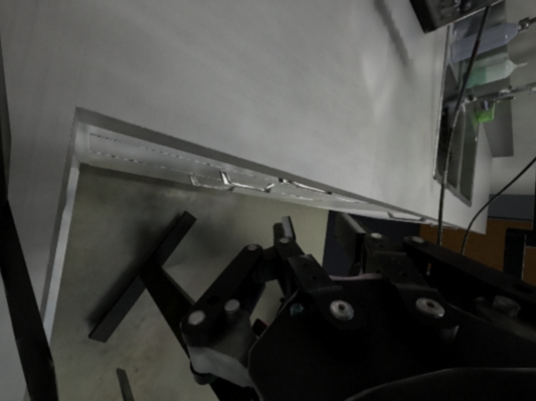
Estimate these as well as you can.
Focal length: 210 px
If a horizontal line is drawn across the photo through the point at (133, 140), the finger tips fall below it.
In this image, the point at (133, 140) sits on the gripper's left.
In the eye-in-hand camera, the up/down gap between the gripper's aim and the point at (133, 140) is 57 millimetres up.
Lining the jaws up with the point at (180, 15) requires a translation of 102 millimetres left and 154 millimetres up.
